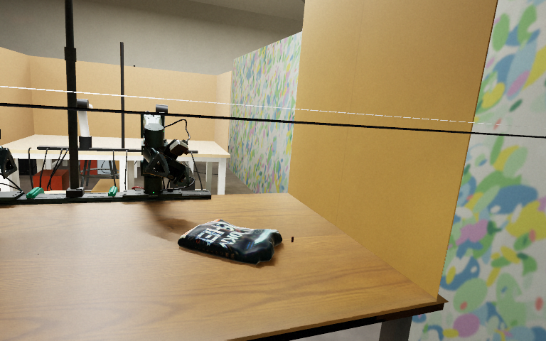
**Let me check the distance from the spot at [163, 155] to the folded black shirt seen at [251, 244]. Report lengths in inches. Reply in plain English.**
Taking depth into account, the spot at [163, 155] and the folded black shirt seen at [251, 244] are 15.0 inches apart.

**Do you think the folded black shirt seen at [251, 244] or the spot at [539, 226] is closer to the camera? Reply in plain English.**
Of the folded black shirt seen at [251, 244] and the spot at [539, 226], the lower depth value goes to the folded black shirt seen at [251, 244].

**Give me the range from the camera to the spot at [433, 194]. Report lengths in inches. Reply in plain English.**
The distance between the lens and the spot at [433, 194] is 27.1 inches.

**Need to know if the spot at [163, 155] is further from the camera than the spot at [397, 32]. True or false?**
True.

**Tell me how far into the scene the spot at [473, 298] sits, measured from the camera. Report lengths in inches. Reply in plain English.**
From the lens, the spot at [473, 298] is about 51.4 inches away.

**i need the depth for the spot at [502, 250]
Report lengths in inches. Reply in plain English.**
In camera coordinates, the spot at [502, 250] has a depth of 47.2 inches.

